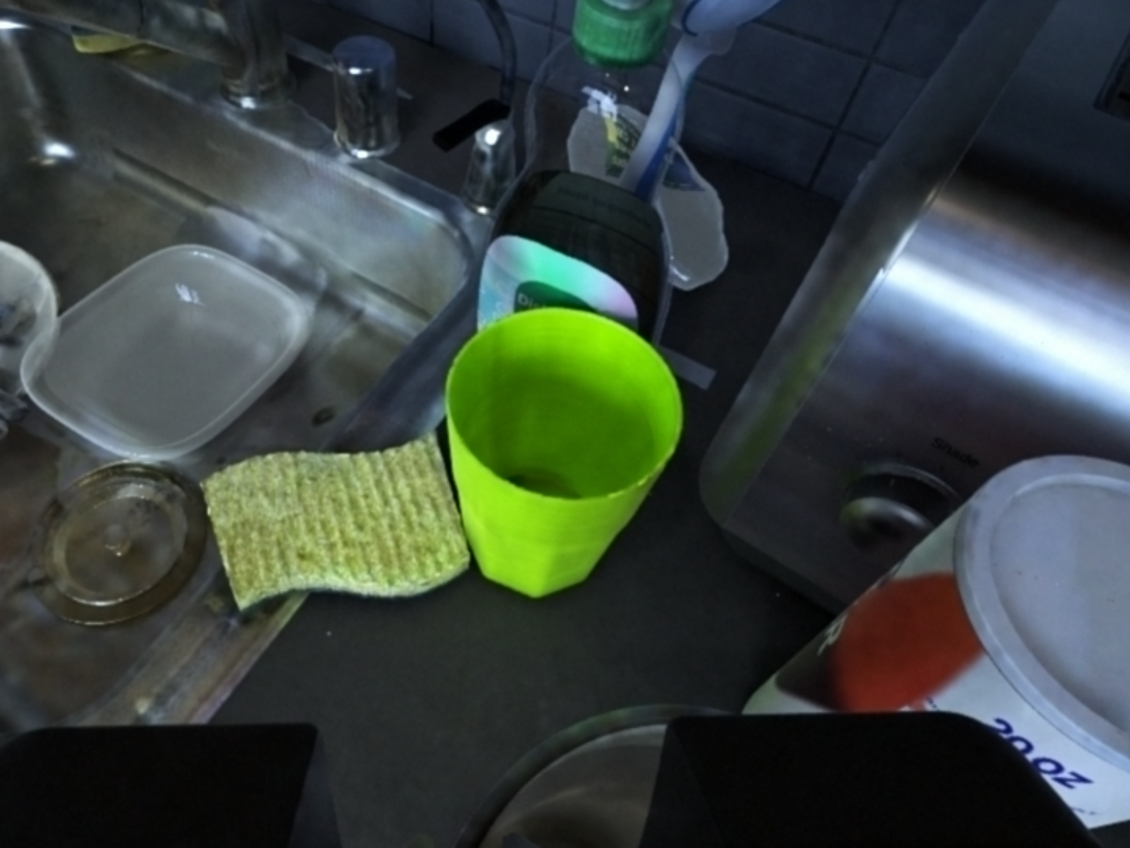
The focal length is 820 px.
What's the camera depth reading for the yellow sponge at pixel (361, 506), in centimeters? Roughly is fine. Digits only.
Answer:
37
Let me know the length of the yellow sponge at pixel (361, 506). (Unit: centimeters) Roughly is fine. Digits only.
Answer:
11
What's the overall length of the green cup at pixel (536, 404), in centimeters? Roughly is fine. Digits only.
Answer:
12
